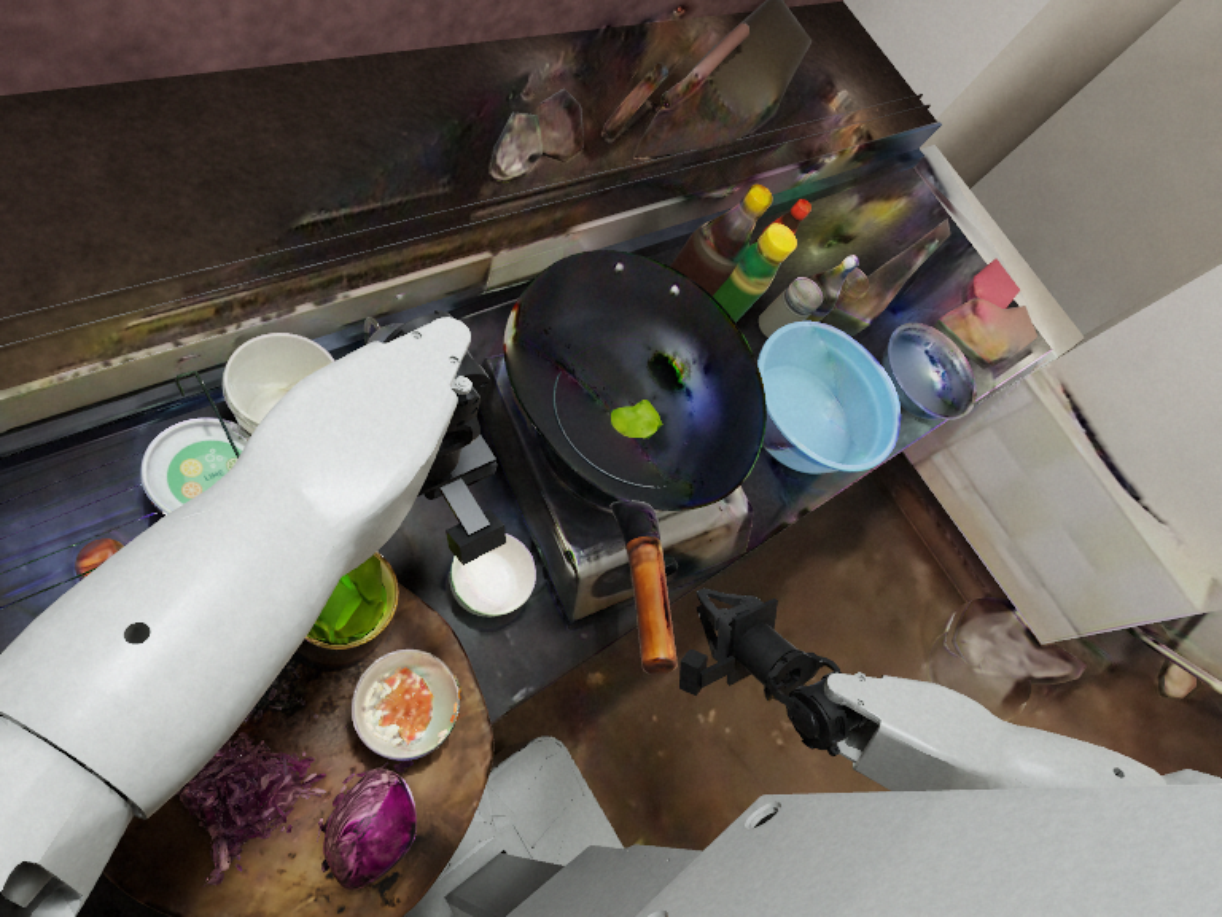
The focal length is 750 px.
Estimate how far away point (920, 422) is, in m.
1.451
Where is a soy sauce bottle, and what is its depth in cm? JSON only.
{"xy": [704, 257], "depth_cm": 118.3}
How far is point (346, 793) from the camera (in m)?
0.770
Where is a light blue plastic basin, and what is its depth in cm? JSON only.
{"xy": [826, 408], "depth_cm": 135.8}
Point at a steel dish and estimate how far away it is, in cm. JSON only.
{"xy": [939, 365], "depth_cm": 153.0}
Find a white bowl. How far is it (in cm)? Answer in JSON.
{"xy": [444, 704], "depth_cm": 81.9}
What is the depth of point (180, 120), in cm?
97.3
